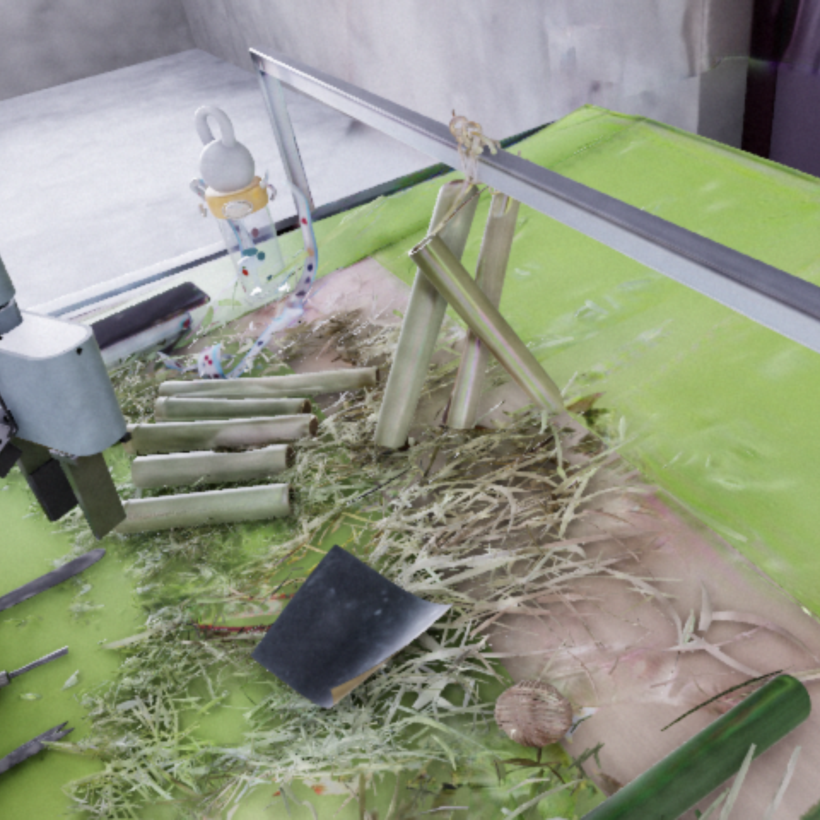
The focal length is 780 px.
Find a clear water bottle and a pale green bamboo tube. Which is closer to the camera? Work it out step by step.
Clear water bottle: pixel (245, 193), depth ≈ 103.7 cm
Pale green bamboo tube: pixel (228, 470), depth ≈ 81.3 cm
Comparison: 81.3 < 103.7
Closer to the camera: pale green bamboo tube
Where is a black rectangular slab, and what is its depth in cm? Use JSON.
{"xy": [164, 306], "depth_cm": 109.3}
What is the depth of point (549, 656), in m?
0.619
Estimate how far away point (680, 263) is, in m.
0.537
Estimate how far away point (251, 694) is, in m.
0.626
